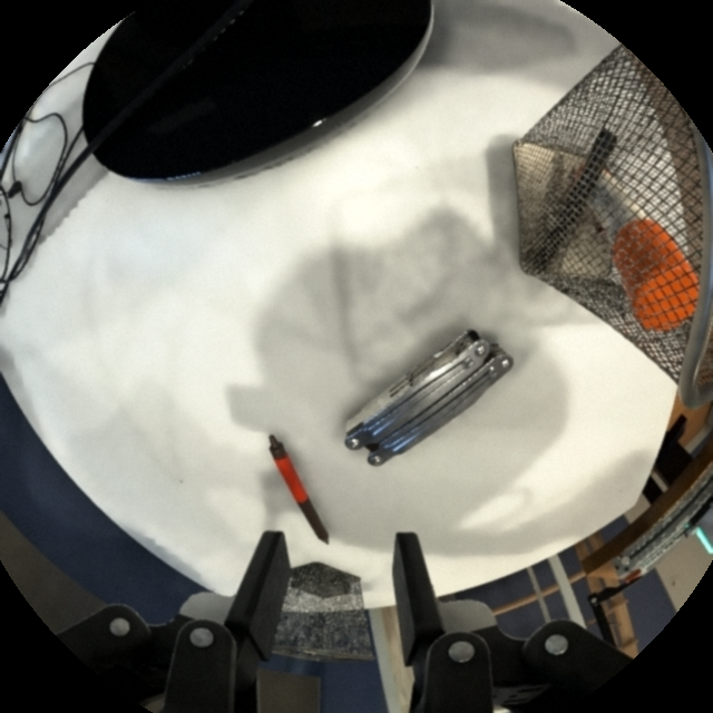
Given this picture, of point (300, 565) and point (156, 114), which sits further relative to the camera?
point (300, 565)

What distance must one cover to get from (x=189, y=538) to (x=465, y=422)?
33.2cm

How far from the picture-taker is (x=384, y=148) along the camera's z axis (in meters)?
0.10

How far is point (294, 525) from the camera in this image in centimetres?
21.4

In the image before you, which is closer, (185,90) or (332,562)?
(185,90)

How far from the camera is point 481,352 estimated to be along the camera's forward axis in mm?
122

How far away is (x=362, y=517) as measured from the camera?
0.671 ft

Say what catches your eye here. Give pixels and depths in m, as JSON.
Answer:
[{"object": "mesh pen holder", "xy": [595, 254], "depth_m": 0.113}]

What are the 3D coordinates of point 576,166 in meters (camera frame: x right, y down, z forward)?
(0.117, -0.101, 0.094)

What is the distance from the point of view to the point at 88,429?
18.3 cm

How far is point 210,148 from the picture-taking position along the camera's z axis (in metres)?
0.09

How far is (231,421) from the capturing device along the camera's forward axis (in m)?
0.17

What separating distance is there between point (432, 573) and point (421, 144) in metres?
0.40

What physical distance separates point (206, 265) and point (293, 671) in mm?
890

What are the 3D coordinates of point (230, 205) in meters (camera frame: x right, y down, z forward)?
(-0.061, -0.072, 0.113)

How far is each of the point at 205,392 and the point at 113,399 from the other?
0.10 metres

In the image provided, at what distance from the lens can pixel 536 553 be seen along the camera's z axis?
261mm

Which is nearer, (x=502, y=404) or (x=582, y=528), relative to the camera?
(x=502, y=404)
